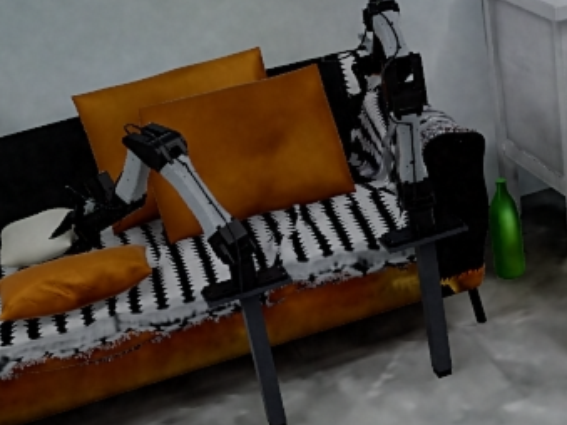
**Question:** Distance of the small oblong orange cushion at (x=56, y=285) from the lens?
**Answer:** About 9.3 ft

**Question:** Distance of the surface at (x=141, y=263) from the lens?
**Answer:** About 9.4 ft

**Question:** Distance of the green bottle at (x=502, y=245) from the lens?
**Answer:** About 11.1 ft

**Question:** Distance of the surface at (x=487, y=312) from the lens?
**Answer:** About 10.8 ft

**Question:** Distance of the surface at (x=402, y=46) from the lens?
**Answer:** About 8.8 ft

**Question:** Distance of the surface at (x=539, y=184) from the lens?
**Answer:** About 13.0 ft

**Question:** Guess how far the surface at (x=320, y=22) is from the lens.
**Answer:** About 11.6 ft

